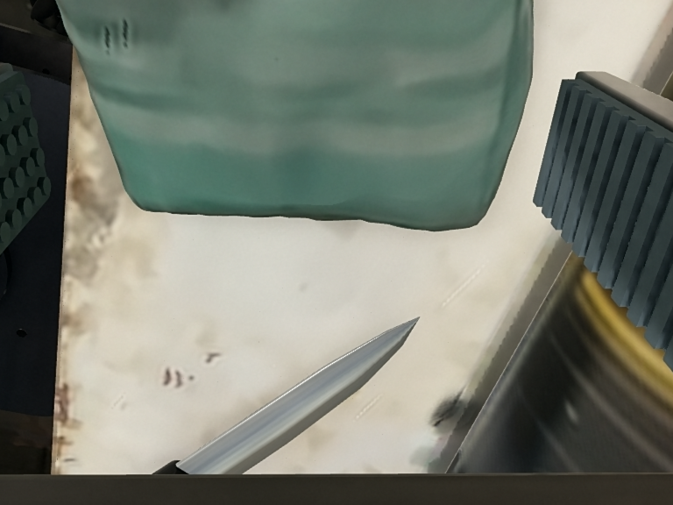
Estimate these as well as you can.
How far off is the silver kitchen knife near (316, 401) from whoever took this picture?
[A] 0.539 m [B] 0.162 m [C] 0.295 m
[C] 0.295 m
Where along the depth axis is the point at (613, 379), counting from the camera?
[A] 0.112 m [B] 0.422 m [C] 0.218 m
[C] 0.218 m
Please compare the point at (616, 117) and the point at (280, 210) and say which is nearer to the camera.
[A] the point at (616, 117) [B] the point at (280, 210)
[A] the point at (616, 117)
